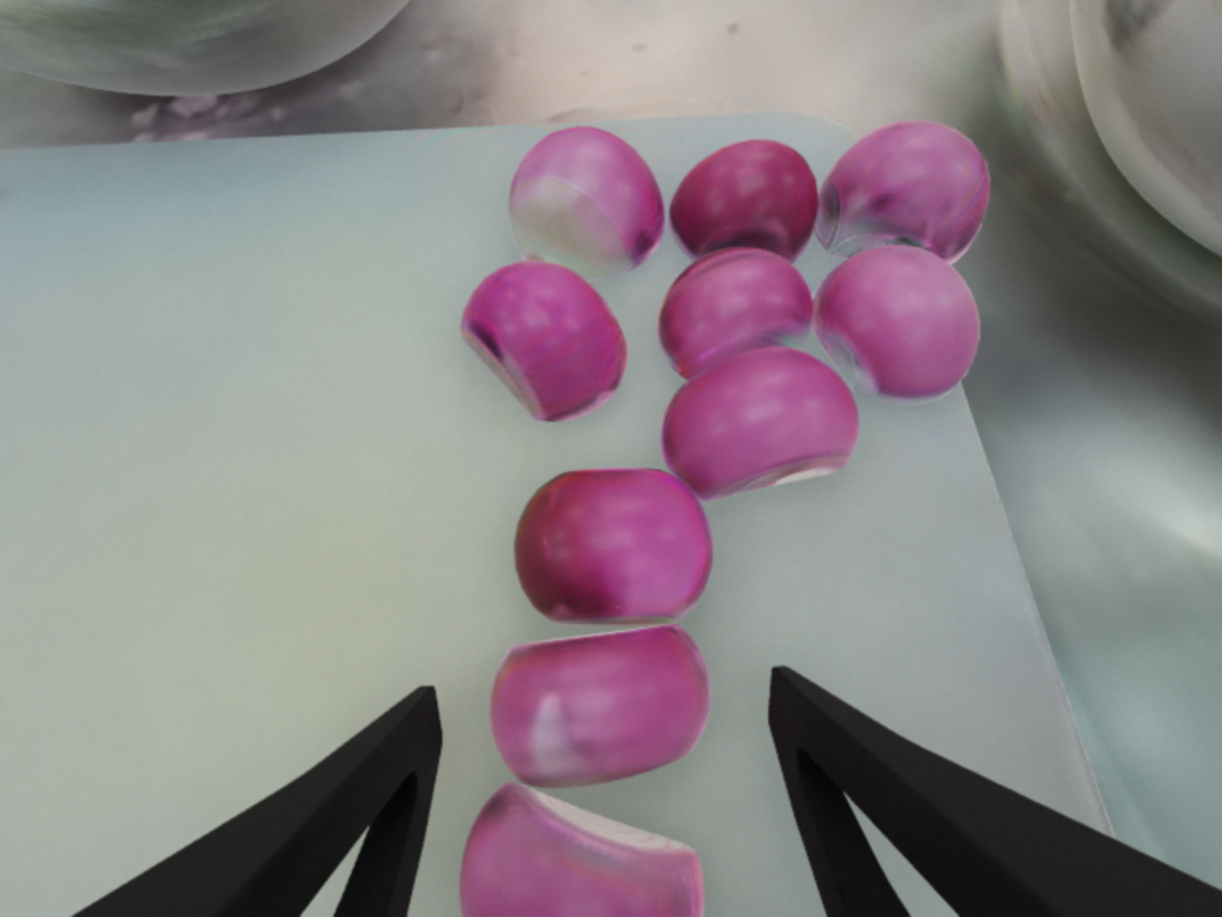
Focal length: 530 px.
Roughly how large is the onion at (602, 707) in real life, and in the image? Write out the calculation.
Physical size ~ 4.8 cm
Endpoints: (490, 723), (711, 693)
Size in pixels = sqrt((711 - 490)**2 + (723 - 693)**2) = 223 px
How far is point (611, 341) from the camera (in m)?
0.140
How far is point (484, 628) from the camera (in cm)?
13.1
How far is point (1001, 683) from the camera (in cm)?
12.9
